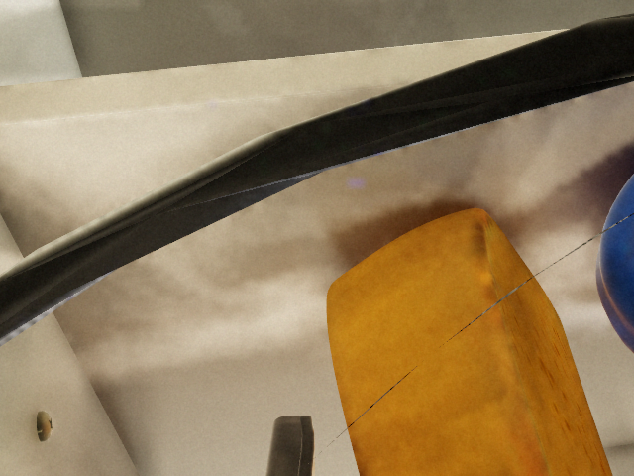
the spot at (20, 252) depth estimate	17.9cm
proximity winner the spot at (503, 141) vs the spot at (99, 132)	the spot at (99, 132)
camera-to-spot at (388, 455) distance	15.1cm
